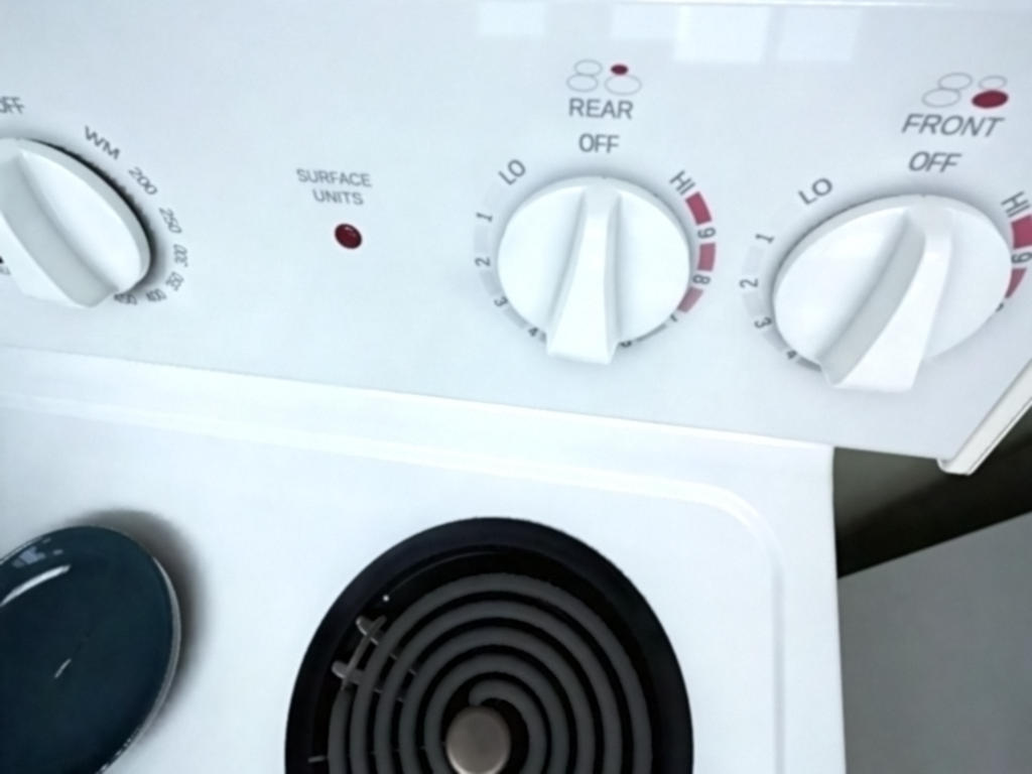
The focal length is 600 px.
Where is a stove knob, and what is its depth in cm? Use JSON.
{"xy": [607, 247], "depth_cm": 14.0}
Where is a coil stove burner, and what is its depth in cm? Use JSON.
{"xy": [473, 746], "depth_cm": 26.9}
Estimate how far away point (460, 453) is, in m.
0.334
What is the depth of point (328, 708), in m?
0.297
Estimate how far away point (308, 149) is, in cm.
15.9
